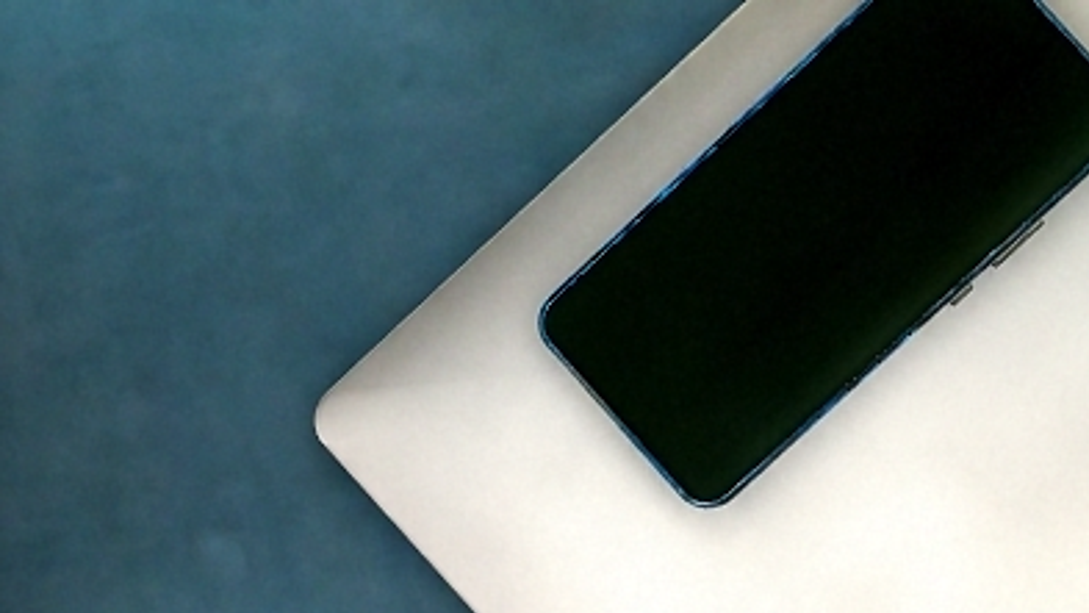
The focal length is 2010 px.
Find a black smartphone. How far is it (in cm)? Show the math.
Pixel: (813, 184)
Endpoints: (618, 427), (1055, 16)
Size in pixels = sqrt((1055 - 618)^2 + (427 - 16)^2) = 600 px
True size ≈ 16.2 cm
Distance from the camera = focal length * true size / size in pixels = 2010 * 16.2 / 600 = 54.3 cm
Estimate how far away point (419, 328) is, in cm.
56.4
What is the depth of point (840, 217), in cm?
54.4
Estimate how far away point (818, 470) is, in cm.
55.3
